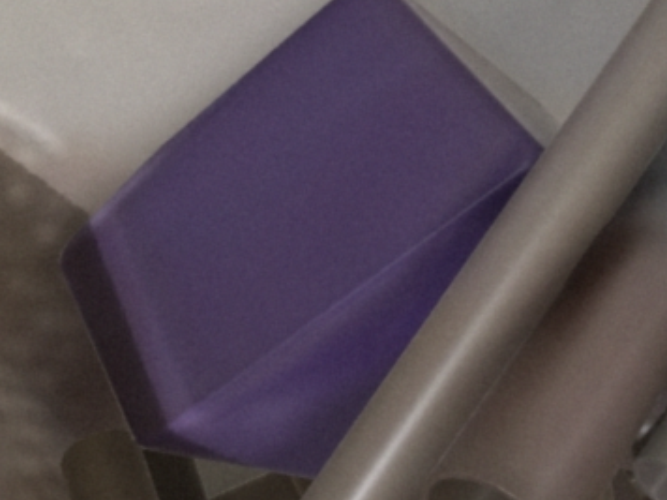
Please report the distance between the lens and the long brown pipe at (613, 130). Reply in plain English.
In camera coordinates, the long brown pipe at (613, 130) has a depth of 22.6 cm.
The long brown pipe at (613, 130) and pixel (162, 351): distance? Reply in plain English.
The direct distance between the long brown pipe at (613, 130) and pixel (162, 351) works out to 11.8 cm.
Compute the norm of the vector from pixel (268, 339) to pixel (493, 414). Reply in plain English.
From pixel (268, 339) to pixel (493, 414) it is 7.0 cm.
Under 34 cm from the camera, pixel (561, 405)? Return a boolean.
True
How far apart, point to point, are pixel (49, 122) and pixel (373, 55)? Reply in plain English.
Straight-line distance, pixel (49, 122) to pixel (373, 55): 8.0 cm.
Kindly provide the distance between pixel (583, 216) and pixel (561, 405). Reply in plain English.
Taking depth into account, pixel (583, 216) and pixel (561, 405) are 4.5 cm apart.
